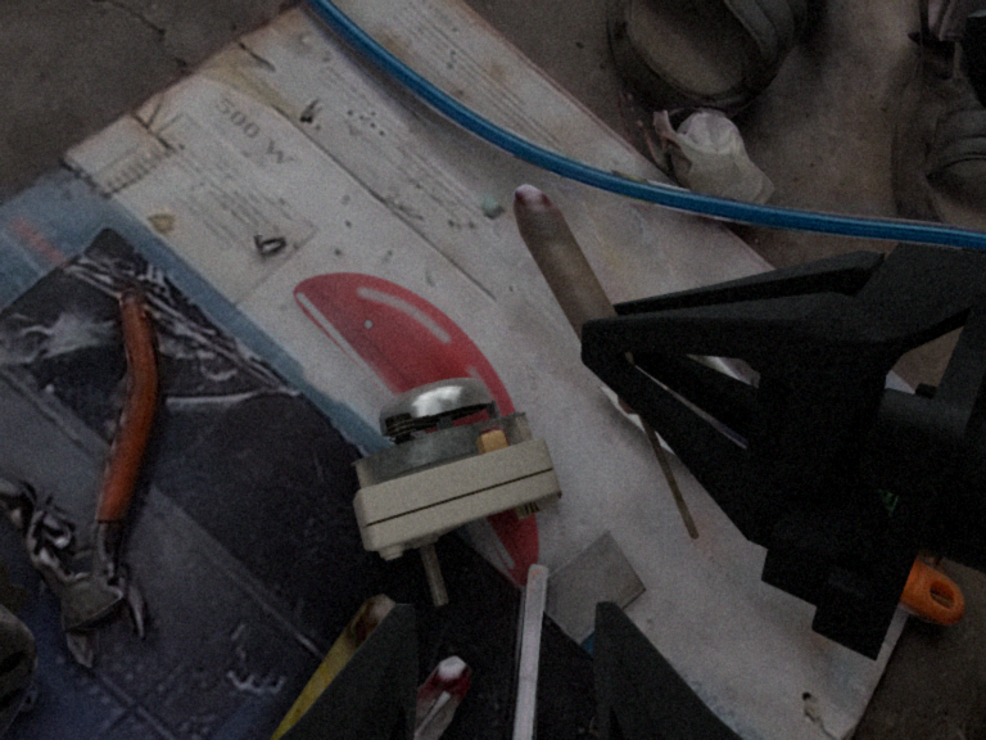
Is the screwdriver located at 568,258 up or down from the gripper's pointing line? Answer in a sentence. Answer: You'd move up.
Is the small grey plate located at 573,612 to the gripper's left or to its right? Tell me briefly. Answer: Right for the small grey plate located at 573,612.
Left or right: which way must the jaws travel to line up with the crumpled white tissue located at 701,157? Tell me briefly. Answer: Right, judging by the image.
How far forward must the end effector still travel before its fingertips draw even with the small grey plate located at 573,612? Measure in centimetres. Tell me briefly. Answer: Looks like 12.1 centimeters.
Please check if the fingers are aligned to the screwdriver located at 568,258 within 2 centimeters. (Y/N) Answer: N
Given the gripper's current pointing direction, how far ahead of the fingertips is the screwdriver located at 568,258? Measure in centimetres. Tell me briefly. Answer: 12.4 centimeters forward.
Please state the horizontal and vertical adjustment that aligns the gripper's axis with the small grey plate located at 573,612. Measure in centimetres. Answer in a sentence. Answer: Move the gripper 3.0 centimeters right and 11.1 centimeters down.
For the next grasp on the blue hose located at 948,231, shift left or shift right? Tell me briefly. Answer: Right, as far as I can tell.
